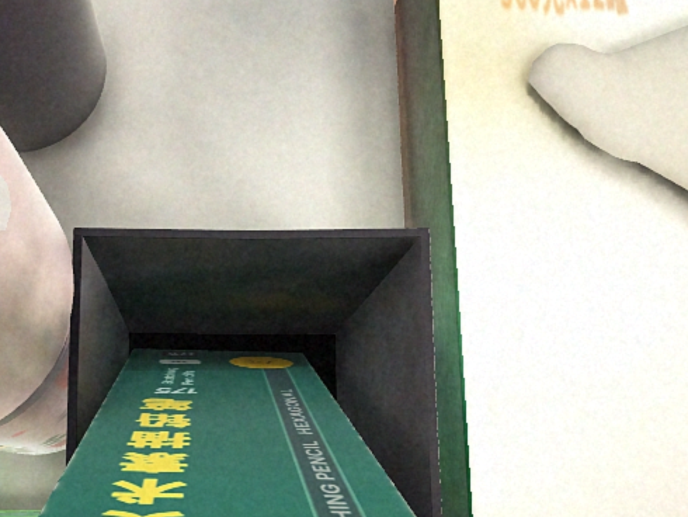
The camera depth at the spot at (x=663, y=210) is 23.2 cm.
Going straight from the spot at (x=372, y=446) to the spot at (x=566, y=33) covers 13.1 cm.
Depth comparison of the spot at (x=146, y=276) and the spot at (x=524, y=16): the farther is the spot at (x=524, y=16).
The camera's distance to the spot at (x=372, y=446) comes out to 19.8 cm.
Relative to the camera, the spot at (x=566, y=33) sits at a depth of 24.1 cm.
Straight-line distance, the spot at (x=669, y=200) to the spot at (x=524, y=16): 6.6 cm.
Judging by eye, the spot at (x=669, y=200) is 23.3 cm from the camera.
